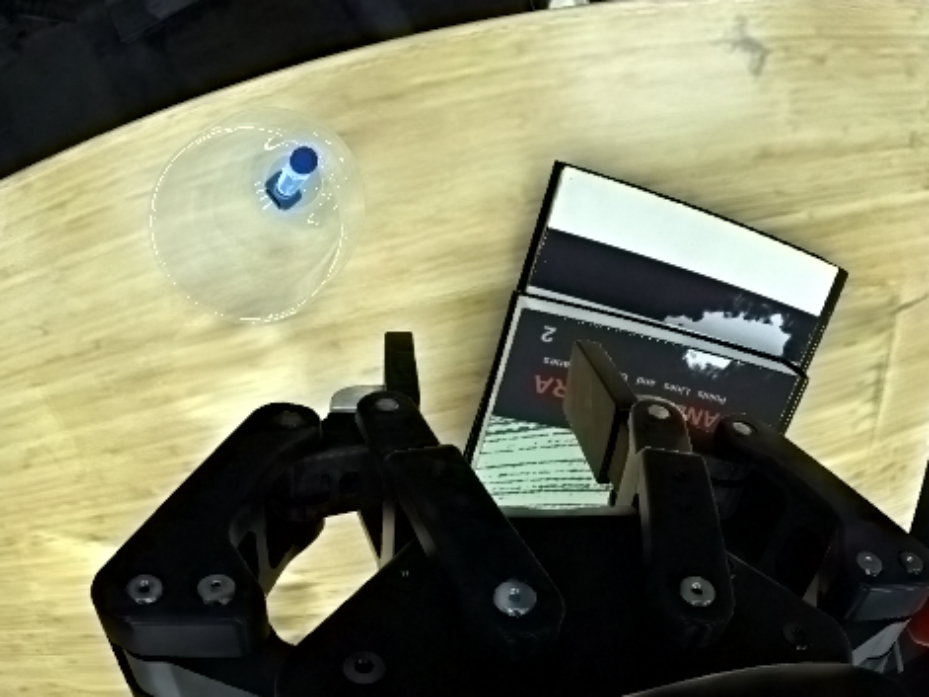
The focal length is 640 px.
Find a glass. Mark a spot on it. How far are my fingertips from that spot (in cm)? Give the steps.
Where the fingertips would meet: at (489, 365), depth: about 17.2 cm
Glass: at (210, 186), depth: about 28.2 cm
Forward = object depth - fingertip depth = 28.2 - 17.2 = 11.0 cm
Right of the fingertips: about -11.5 cm
Down from the fingertips: about -8.8 cm
Total distance = sqrt(forward^2 + right^2 + down^2) = sqrt(11.0^2 + (-11.5)^2 + (-8.8)^2) = 18.2 cm
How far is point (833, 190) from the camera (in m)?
0.347
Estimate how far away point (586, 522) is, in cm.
9.8
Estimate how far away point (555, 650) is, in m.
0.075
